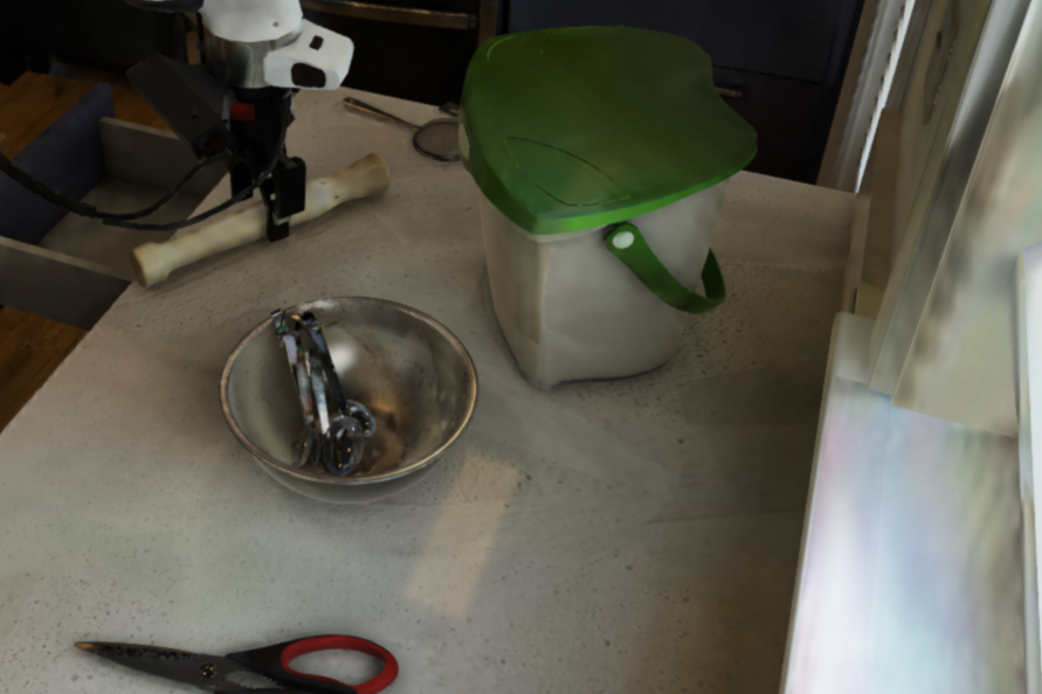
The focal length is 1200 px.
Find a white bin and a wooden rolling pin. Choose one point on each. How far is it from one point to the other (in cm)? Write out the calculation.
White bin: pixel (606, 217), depth ≈ 86.3 cm
Wooden rolling pin: pixel (160, 262), depth ≈ 112.0 cm
Offset across the image ≈ 36.4 cm
Depth offset = 112.0 - 86.3 = 25.7 cm
Distance = √(offset across the image² + depth offset²) = √(36.4² + 25.7²) = 44.6 cm
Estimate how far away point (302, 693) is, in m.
0.78
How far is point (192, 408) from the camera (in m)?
1.01
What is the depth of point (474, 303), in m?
1.11
